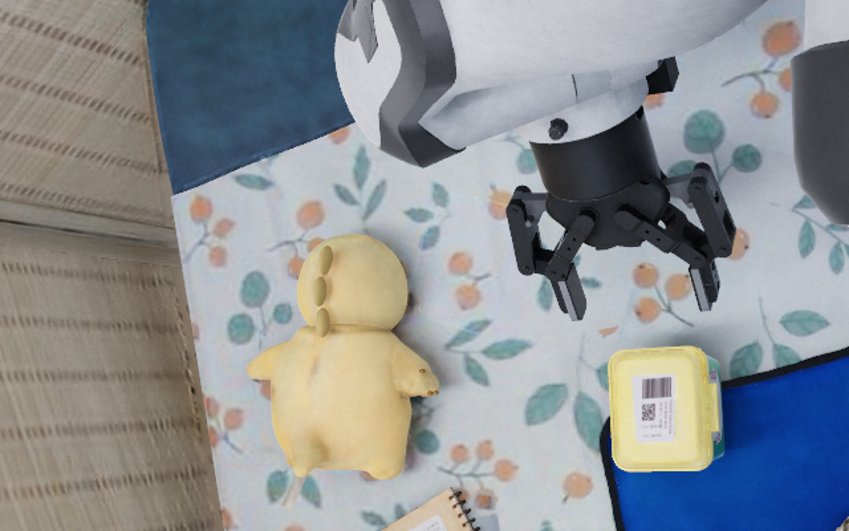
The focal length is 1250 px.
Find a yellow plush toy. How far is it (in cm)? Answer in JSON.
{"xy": [323, 385], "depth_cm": 99.2}
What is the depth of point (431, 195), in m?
1.080
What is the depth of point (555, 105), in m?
0.649
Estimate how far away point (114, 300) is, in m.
1.475
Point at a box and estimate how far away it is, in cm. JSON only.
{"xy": [666, 418], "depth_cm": 89.0}
